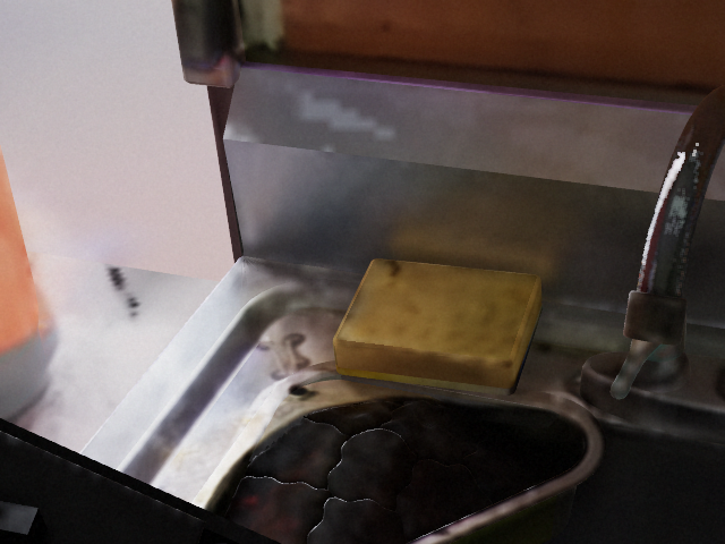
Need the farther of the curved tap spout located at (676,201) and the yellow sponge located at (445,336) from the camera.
Farther: the yellow sponge
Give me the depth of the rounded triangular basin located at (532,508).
The rounded triangular basin located at (532,508) sits about 27.8 in away.
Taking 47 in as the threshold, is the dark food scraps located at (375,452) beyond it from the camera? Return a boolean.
False
